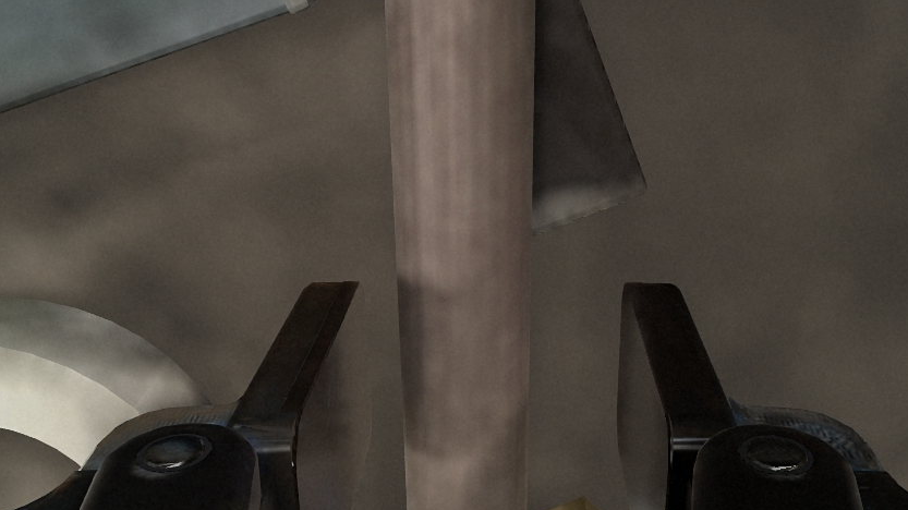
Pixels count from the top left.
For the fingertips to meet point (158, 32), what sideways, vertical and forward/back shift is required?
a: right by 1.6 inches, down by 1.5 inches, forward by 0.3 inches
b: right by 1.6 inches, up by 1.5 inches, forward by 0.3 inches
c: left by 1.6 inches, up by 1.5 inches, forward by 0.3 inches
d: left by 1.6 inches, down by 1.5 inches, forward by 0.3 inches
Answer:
c
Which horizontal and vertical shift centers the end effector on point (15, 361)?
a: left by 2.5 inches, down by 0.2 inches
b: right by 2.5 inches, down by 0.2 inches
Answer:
a
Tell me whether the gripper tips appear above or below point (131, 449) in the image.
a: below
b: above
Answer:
b
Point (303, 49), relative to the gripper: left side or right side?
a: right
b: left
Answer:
b
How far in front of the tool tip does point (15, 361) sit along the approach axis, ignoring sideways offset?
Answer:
0.3 inches
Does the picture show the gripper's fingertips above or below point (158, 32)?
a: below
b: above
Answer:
a
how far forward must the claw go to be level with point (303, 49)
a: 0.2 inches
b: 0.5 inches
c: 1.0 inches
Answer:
c
